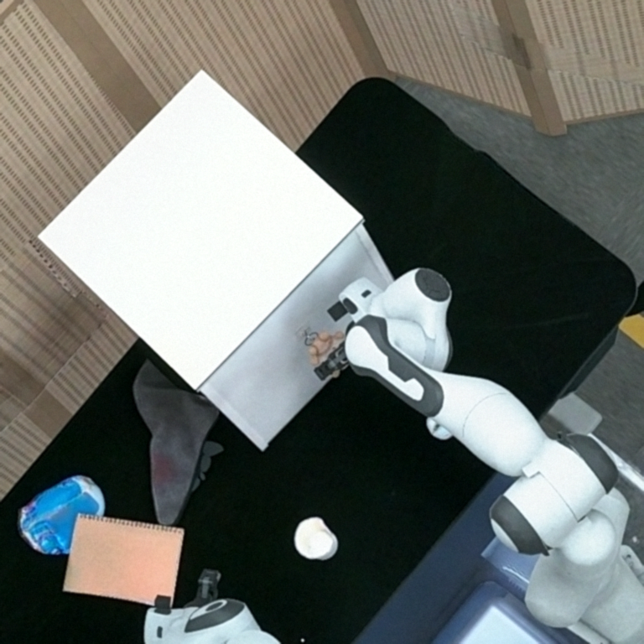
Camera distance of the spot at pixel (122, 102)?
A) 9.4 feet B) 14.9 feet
B
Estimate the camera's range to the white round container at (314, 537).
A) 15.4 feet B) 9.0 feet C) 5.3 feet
A
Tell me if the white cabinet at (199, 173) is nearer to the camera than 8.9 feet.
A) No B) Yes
A
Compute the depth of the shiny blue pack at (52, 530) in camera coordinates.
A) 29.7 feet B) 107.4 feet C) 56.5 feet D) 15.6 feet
D
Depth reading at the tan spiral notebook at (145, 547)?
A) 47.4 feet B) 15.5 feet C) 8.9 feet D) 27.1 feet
B
